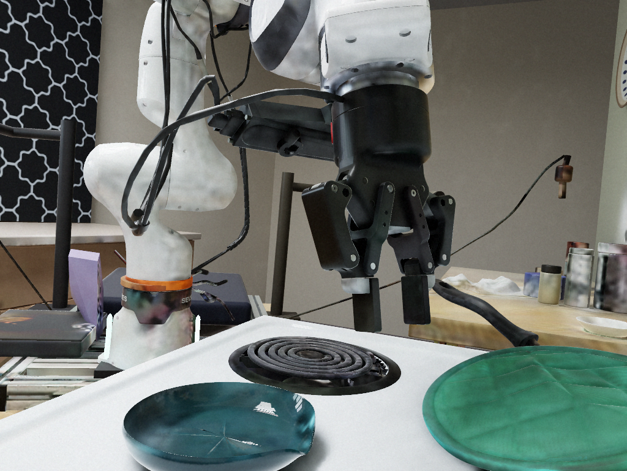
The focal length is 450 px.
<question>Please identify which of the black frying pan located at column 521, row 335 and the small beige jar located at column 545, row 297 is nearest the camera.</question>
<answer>the black frying pan</answer>
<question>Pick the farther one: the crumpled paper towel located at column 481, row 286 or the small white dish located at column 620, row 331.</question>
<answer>the crumpled paper towel</answer>
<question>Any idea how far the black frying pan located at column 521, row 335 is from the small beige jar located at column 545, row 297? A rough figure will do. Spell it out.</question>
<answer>twenty-eight inches</answer>
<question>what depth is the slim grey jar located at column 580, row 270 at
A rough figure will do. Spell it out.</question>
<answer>forty-two inches</answer>
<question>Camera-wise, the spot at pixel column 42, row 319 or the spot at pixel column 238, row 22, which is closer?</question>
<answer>the spot at pixel column 238, row 22</answer>
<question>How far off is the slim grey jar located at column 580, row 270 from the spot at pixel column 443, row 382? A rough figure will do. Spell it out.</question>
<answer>thirty-two inches</answer>
